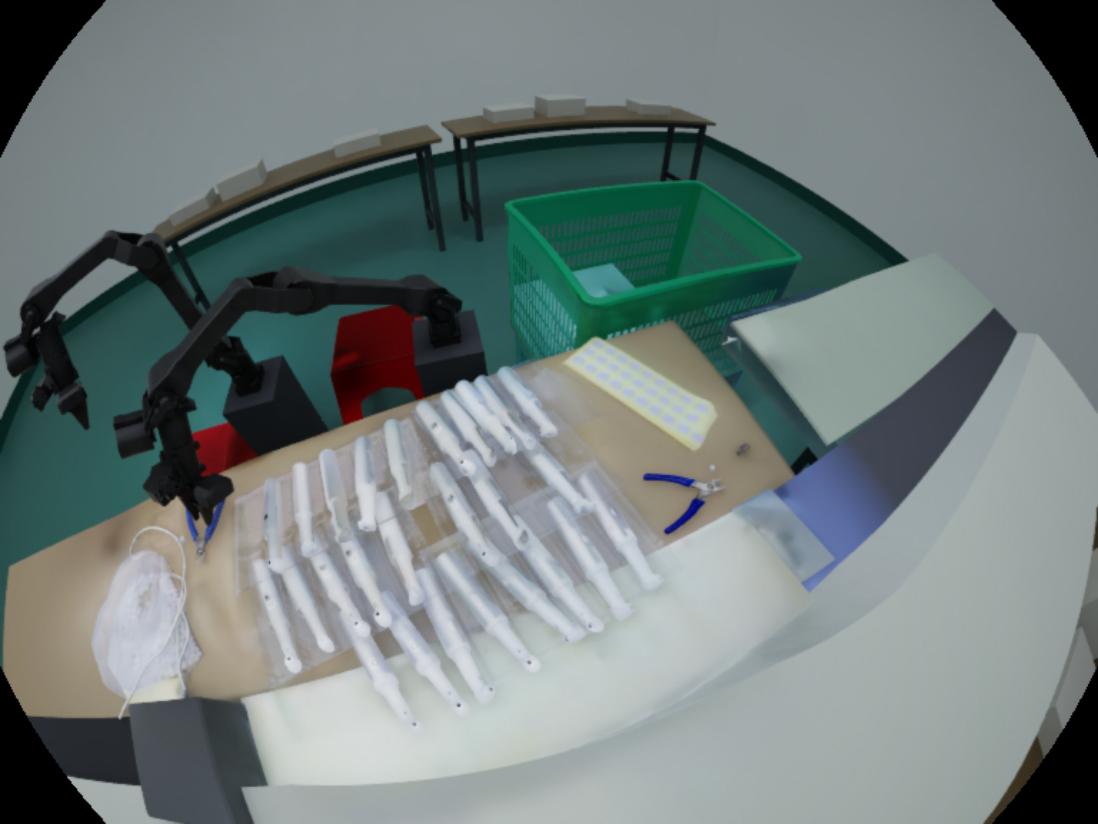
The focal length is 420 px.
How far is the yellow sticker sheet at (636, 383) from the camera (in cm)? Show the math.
Physical span: about 29.1 cm
Opposite edges: (580, 348), (708, 430)
Span in the image = sqrt((708 - 580)^2 + (430 - 348)^2) = 152 px
Depth = focal length * physical span / span in the image = 420 * 29.1 / 152 = 80.4 cm
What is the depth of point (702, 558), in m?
0.545
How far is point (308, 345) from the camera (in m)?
1.914
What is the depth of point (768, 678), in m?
0.382
